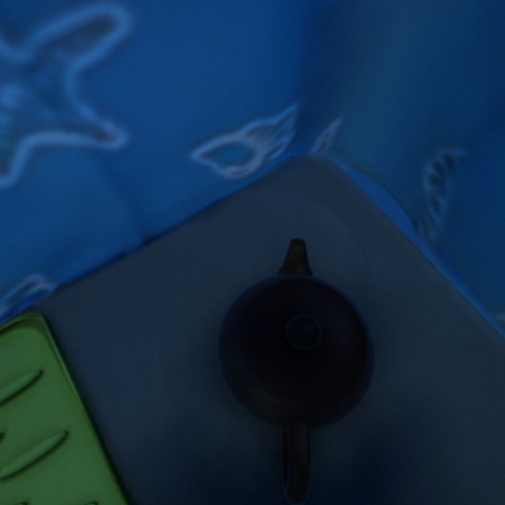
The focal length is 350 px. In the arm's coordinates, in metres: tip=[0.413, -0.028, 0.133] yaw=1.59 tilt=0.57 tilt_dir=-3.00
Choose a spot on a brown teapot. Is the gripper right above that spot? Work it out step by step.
Brown teapot: pixel (294, 425)
Going straight down, the gripper lands at: (231, 442)
Offset right in the image ≈ 0.029 m
Offset up in the image ≈ 0.010 m
Image right, in the arm's axes = (cos(yaw), sin(yaw)) = (cos(1.59), sin(1.59)) = (-0.019, 1.000)
Image up, in the arm's axes = (-sin(yaw), cos(yaw)) = (-1.000, -0.019)
Move = offset right * image right + offset up * image up = 0.029 * (-0.019, 1.000) + 0.010 * (-1.000, -0.019) = (-0.011, 0.029) m
Target = tip + move = (0.413, -0.028) + (-0.011, 0.029) = (0.402, 0.001) m
Length of the move = sqrt((-0.011)^2 + 0.029^2) = 0.031 m
Lined up (within 0.02 m)? 0.031 >= 0.02, so no
